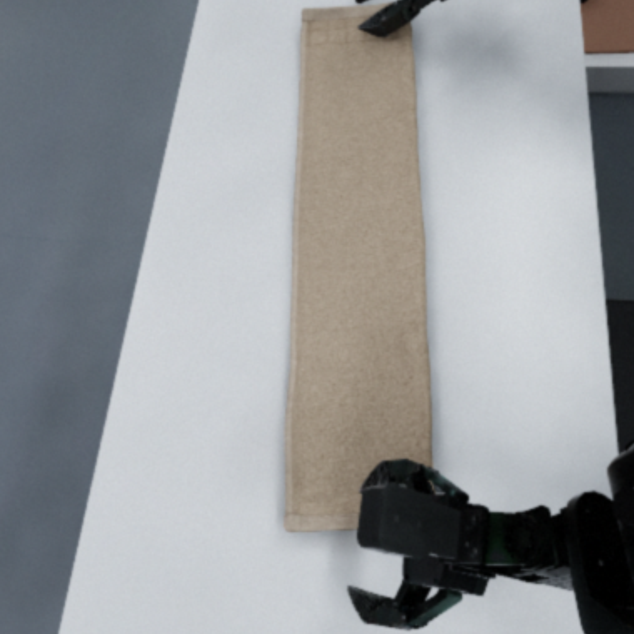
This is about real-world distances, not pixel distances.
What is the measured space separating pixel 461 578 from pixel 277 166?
614 millimetres

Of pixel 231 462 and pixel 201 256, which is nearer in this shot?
pixel 231 462

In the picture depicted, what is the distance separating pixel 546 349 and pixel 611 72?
1.48 meters

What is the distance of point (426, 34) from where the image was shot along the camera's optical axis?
3.364 ft

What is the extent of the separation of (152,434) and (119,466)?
55 millimetres

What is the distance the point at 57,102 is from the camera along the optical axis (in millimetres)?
2041

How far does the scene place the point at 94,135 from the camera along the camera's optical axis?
1.98 meters

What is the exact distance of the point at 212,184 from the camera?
2.946 ft

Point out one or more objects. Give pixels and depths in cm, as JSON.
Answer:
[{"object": "tan towel", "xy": [334, 341], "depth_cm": 77.4}]

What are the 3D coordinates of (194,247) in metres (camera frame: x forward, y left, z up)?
(0.850, 0.170, 0.094)

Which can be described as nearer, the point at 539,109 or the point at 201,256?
the point at 201,256

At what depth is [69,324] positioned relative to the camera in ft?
5.49

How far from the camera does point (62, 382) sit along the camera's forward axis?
159.4 cm

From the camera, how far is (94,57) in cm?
212.9

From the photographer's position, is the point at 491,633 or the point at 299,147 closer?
the point at 491,633

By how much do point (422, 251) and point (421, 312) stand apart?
91 millimetres

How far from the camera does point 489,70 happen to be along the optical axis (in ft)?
3.25

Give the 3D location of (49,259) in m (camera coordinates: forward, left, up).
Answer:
(1.769, 0.790, 0.170)
